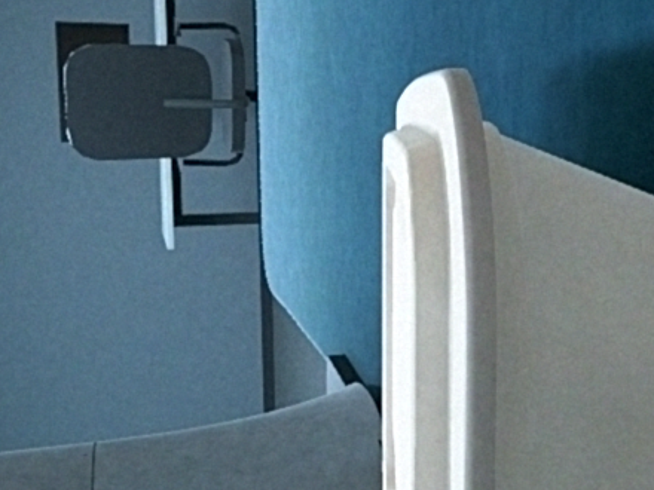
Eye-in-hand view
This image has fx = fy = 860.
Q: What's the additional depth of pixel (565, 95) compared with pixel (483, 322)? I need it in metres. Roughly is fine. Just the number.
A: 0.16
Q: Please report the distance between the lens and pixel (384, 52). I need it in metres. Roughly is fine. Just the number.
A: 0.43
Q: How far off is pixel (219, 429) from whoever took this picture? I need it in metres. Roughly is fine. Just the number.
A: 0.46
